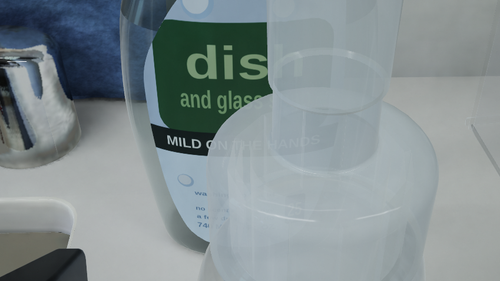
By how much, and which way, is the surface at (30, 241) off to the side of the gripper?
A) 0.118m left B) 0.118m right
=> A
What is the lateral distance, with direction, from the gripper tips to the surface at (197, 110)?
A) 0.032m left B) 0.032m right
=> A
What is the projected distance from the fingertips to the surface at (30, 241) along the approach direction?
A) 0.185m B) 0.115m C) 0.297m
=> A
How deep is the surface at (197, 110) relative to the fingertips, in the gripper's pointing direction?
A) 0.182m B) 0.113m
=> B
